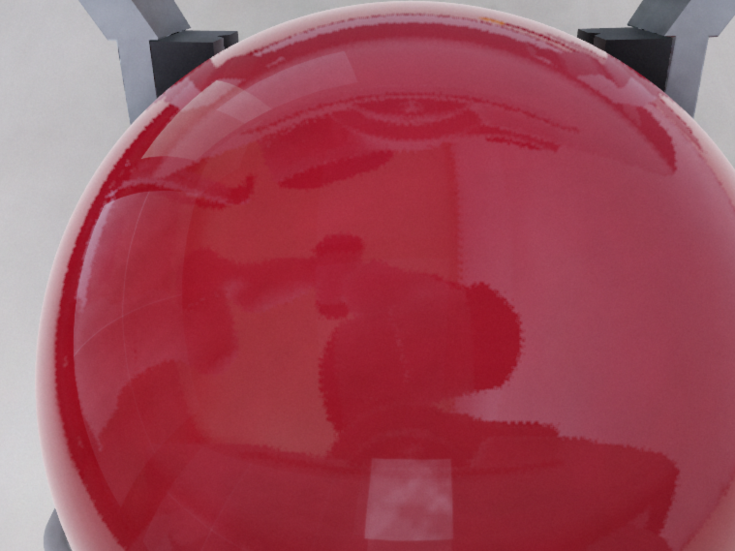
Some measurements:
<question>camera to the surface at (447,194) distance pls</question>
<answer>About 2.3 inches.</answer>
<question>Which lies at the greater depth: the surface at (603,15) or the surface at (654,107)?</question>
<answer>The surface at (603,15).</answer>
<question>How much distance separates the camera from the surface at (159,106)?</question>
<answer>About 3.0 inches.</answer>
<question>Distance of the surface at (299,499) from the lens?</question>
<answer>About 2.1 inches.</answer>
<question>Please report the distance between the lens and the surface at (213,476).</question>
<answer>About 2.2 inches.</answer>
